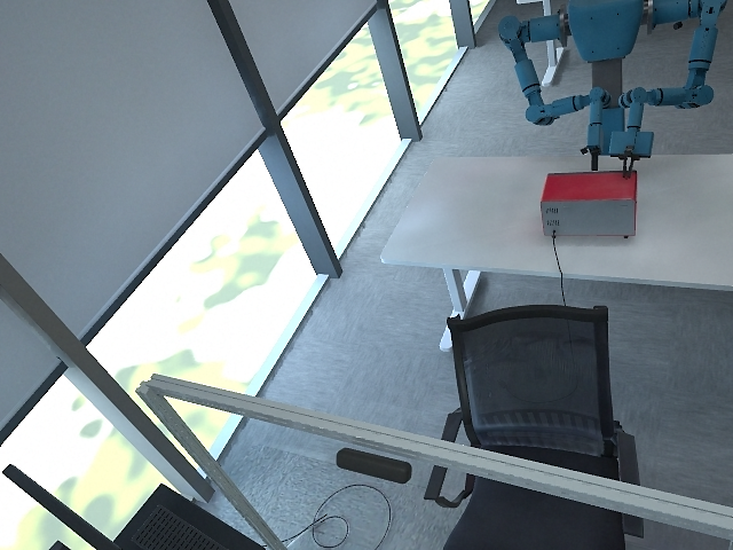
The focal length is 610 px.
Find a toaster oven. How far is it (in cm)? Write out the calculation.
Pixel: (613, 196)
Endpoints: (540, 202), (636, 202)
Size in the image = 636 - 540 = 96 px
Actual size ≈ 33.3 cm
Distance = focal length * actual size / size in the image = 610 * 33.3 / 96 = 211.6 cm
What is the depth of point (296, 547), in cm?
258.7
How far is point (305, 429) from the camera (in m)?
1.002
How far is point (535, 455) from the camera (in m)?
2.050
